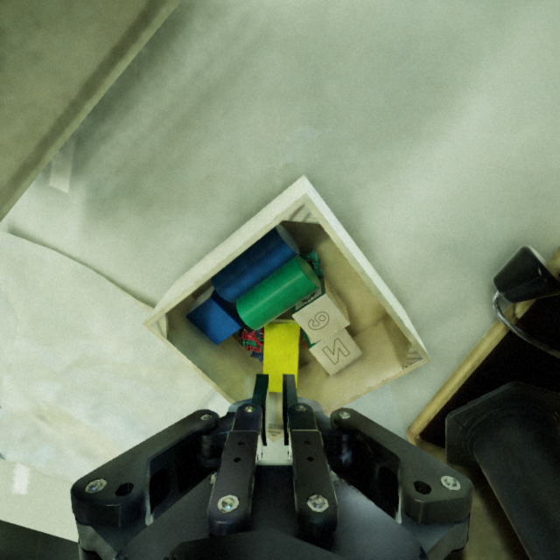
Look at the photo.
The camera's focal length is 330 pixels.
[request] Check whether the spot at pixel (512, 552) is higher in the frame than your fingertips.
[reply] nope
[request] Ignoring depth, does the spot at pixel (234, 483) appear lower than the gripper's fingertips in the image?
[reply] yep
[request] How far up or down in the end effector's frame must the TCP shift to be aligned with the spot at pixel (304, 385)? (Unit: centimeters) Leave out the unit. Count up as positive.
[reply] -3.2
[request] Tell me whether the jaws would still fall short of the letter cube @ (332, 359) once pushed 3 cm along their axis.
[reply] yep
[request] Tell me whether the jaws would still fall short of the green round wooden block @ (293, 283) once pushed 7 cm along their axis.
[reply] nope
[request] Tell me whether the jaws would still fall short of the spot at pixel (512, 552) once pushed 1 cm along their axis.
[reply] yep
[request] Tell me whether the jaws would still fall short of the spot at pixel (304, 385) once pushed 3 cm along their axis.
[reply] yep
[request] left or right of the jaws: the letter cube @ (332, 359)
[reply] right
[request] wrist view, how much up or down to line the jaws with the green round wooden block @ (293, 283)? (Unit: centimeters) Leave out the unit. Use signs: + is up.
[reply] 5.7
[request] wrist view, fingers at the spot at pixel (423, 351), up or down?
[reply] up
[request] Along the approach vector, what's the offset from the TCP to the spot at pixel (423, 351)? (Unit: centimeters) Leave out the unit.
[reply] 1.1
